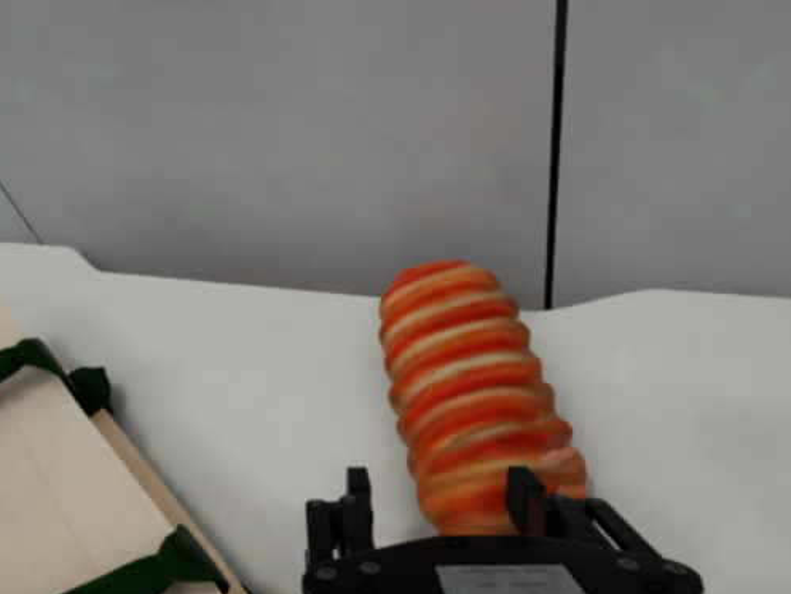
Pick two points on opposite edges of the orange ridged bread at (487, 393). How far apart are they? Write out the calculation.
Actual size ≈ 6.3 cm
Opposite edges: (397, 420), (543, 378)
Apparent size = sqrt((543 - 397)^2 + (420 - 378)^2) = 152 px
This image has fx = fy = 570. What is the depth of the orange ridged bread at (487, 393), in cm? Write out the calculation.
Depth = focal length * actual size / apparent size = 570 * 6.3 / 152 = 23.6 cm
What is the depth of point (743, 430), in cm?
22.9
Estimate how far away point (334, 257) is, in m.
0.367
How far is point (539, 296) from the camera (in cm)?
32.9
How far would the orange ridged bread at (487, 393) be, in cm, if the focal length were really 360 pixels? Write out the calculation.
Depth = focal length * actual size / apparent size = 360 * 6.3 / 152 = 14.9 cm
